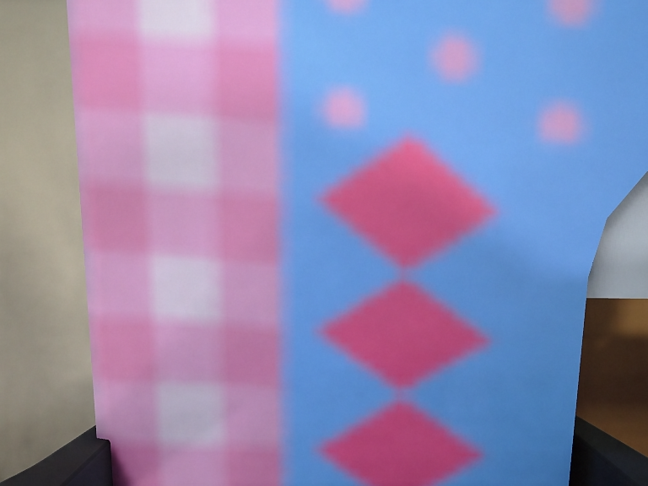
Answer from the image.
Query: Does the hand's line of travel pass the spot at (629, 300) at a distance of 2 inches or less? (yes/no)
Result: no
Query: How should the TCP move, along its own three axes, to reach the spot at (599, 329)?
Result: 2.8 inches to the right, 0.7 inches down, 2.5 inches forward
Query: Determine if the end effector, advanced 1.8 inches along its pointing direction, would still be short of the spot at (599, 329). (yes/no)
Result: yes
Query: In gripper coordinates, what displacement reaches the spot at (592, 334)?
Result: 2.7 inches to the right, 0.7 inches down, 2.5 inches forward
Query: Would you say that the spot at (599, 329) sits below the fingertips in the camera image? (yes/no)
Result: no
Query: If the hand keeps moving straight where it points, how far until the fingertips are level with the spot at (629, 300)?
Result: 2.6 inches
